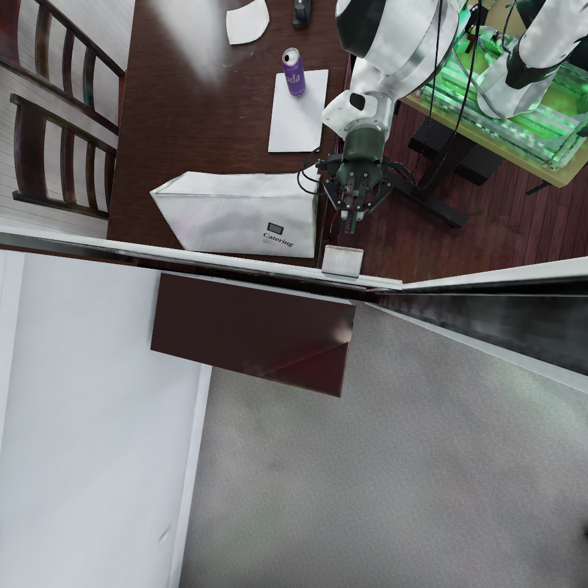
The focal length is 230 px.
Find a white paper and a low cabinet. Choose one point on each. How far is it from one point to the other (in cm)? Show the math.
White paper: pixel (243, 22), depth: about 90.5 cm
Low cabinet: pixel (259, 316), depth: about 98.7 cm
Offset across the image: about 118.1 cm
Depth offset = 98.7 - 90.5 = 8.2 cm
Total distance = sqrt(offset across the image^2 + depth offset^2) = sqrt(118.1^2 + 8.2^2) = 118.4 cm
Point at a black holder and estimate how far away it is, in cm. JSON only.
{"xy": [303, 14], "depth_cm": 82.5}
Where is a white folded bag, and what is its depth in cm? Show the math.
Position in the image: (221, 217)
Opposite edges: (230, 253), (235, 174)
Size in pixels = sqrt((235 - 230)^2 + (253 - 174)^2) = 79 px
Real size: about 29.5 cm
Distance from the camera = focal length * real size / size in pixels = 230 * 29.5 / 79 = 85.9 cm
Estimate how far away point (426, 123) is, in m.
1.261
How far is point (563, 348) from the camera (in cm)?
25.3
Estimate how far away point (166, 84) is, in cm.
98.0
